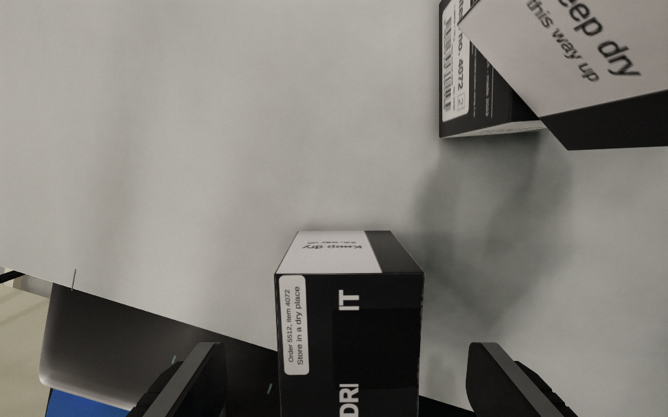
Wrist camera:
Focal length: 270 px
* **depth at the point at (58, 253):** 5.5 inches
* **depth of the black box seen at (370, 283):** 3.3 inches
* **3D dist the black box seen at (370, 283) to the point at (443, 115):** 3.3 inches
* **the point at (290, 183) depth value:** 5.2 inches
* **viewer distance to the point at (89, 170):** 5.2 inches
